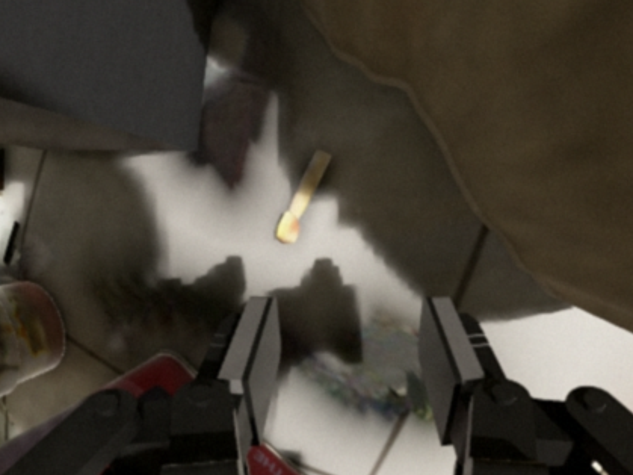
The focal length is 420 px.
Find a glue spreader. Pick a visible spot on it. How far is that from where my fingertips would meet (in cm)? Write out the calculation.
Where the fingertips would meet: at (349, 335), depth ≈ 11.3 cm
Glue spreader: at (296, 208), depth ≈ 23.0 cm
Ahead = object depth − fingertip depth = 23.0 − 11.3 = 11.7 cm
Right of the fingertips ≈ -2.7 cm
Down from the fingertips ≈ -3.2 cm
Straight-line distance = √(ahead² + right² + down²) = √(11.7² + (-2.7)² + (-3.2)²) = 12.4 cm
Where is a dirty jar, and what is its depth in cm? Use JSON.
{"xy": [29, 324], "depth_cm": 22.4}
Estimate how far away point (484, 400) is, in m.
0.07
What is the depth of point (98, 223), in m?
0.26
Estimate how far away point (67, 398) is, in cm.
25.8
